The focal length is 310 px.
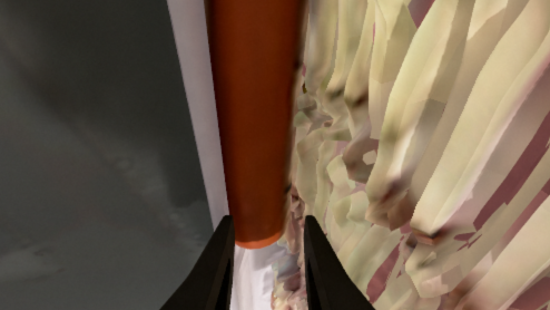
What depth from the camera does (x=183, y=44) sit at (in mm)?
73

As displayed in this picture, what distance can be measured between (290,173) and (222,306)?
0.053 metres

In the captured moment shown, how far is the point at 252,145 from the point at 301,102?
22 millimetres

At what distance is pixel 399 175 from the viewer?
0.202 feet

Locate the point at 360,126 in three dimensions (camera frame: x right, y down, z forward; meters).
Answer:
(0.021, -0.007, 0.077)

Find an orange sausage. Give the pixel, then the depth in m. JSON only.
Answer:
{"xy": [271, 73], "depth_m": 0.087}

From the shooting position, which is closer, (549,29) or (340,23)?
(549,29)

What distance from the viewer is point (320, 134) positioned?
0.328 ft

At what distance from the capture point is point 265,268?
20.3cm

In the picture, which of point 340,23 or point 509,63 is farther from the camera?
point 340,23

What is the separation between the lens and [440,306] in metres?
0.068

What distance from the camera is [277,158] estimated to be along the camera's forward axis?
111mm

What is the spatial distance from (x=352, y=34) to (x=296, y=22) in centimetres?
2.0

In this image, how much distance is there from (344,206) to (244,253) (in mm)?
95

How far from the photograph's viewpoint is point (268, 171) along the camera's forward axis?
0.112 m

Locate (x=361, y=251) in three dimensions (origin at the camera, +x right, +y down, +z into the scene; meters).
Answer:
(0.024, 0.026, 0.085)

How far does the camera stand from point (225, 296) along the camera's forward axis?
10.6cm

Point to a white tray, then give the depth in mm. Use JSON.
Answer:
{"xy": [203, 107], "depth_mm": 86}

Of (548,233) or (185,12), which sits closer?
(548,233)
